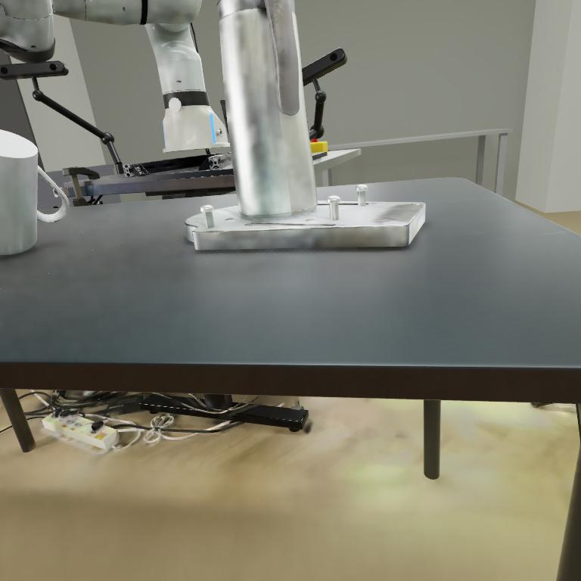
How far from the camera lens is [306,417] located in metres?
1.217

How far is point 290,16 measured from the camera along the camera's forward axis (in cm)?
34.3

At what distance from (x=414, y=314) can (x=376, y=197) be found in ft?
1.463

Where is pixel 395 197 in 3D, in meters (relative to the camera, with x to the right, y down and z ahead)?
(0.164, -0.146, 0.619)

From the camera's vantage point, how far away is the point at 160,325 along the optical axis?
0.816 ft

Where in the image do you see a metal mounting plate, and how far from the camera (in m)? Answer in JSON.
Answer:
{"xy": [359, 225], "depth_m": 0.363}

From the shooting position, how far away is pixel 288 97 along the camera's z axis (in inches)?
14.12

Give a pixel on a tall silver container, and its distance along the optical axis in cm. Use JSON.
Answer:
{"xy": [248, 55], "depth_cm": 38.1}

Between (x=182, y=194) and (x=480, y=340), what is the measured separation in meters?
0.935

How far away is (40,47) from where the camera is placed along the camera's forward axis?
2.700 feet

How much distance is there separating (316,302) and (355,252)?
0.115 meters

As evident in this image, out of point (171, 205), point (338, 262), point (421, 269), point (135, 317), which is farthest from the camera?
point (171, 205)

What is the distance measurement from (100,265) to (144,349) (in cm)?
22.0

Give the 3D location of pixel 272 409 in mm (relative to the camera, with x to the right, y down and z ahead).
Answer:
(-56, 374, 1243)

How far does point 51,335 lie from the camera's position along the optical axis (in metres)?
0.251

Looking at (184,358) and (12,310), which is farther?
(12,310)

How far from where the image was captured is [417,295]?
0.253 m

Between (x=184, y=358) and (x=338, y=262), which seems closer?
(x=184, y=358)

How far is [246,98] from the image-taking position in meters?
0.394
